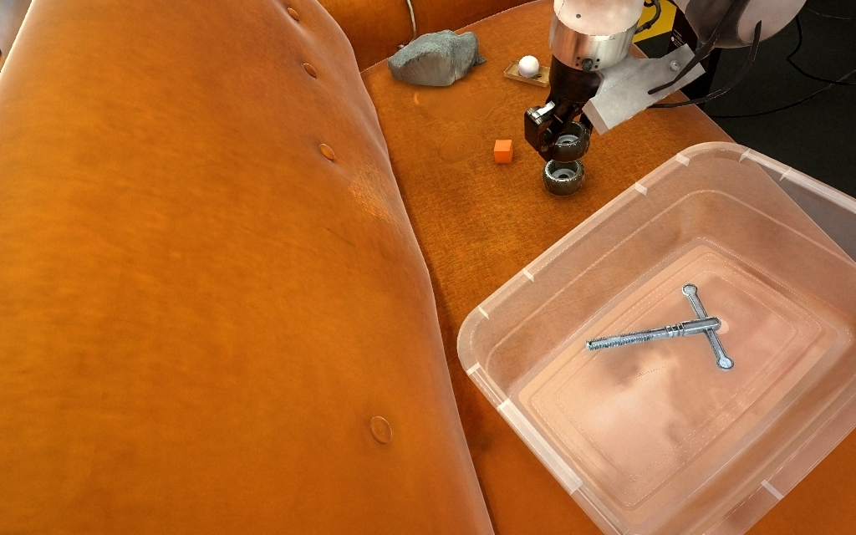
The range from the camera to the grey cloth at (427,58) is 0.95 m.
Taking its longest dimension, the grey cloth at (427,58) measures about 0.16 m.
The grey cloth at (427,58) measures 0.10 m across.
